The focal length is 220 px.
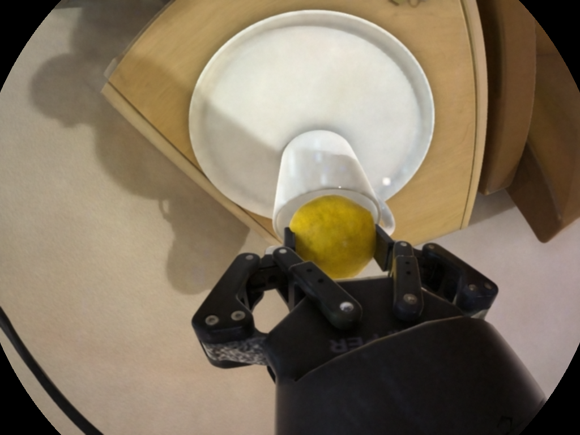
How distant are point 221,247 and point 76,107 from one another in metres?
0.369

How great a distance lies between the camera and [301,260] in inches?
4.26

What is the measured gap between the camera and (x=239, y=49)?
144mm

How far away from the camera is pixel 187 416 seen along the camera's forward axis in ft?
0.638

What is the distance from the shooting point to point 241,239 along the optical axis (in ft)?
1.560

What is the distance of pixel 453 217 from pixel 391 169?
0.739 feet

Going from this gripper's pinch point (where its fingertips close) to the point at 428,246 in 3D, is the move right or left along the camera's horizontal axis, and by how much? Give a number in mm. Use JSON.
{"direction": "right", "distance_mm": 52}

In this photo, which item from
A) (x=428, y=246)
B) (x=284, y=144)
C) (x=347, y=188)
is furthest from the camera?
(x=284, y=144)

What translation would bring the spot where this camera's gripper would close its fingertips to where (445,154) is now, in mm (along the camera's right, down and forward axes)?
(181, -99, 67)

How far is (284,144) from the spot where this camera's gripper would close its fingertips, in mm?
116

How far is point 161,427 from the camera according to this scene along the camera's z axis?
0.502 feet

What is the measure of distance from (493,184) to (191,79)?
1.911ft

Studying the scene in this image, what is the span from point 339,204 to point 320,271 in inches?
2.50

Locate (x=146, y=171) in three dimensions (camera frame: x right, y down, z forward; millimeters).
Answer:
(-233, -75, 297)

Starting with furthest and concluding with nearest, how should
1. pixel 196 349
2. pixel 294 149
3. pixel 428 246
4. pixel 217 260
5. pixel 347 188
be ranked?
pixel 217 260 > pixel 196 349 > pixel 294 149 > pixel 347 188 > pixel 428 246

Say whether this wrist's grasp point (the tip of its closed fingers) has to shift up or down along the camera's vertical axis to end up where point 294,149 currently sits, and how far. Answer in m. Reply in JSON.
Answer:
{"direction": "up", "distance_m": 0.075}

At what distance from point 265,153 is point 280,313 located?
41.5 cm

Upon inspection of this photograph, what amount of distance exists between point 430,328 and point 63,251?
309 millimetres

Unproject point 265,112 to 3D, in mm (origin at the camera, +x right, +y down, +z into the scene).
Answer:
(-24, -104, 197)

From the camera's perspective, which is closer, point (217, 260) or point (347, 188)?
point (347, 188)

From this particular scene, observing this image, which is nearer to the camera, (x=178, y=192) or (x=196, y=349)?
(x=196, y=349)

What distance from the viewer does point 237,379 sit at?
12.18 inches

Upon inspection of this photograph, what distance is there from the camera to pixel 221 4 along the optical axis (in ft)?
0.371

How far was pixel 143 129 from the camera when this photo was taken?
201mm

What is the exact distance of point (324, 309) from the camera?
7.2 cm

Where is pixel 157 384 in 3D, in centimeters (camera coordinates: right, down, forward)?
(-17.5, 22.0, 18.9)

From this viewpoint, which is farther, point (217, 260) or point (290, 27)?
point (217, 260)
